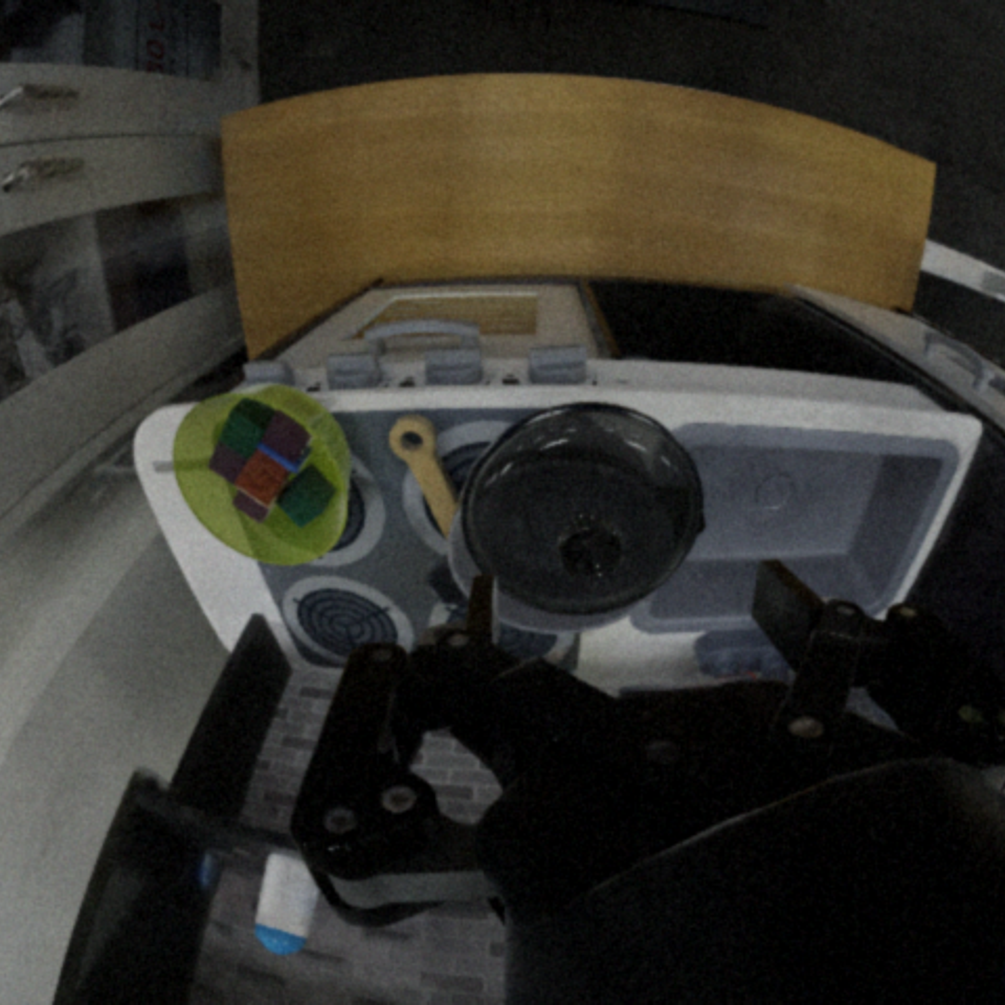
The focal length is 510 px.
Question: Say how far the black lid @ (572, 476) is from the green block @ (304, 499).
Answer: Looks like 170 mm.

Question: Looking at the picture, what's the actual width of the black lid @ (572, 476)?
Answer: The black lid @ (572, 476): about 119 mm.

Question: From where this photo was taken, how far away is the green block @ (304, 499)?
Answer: Approximately 294 mm.

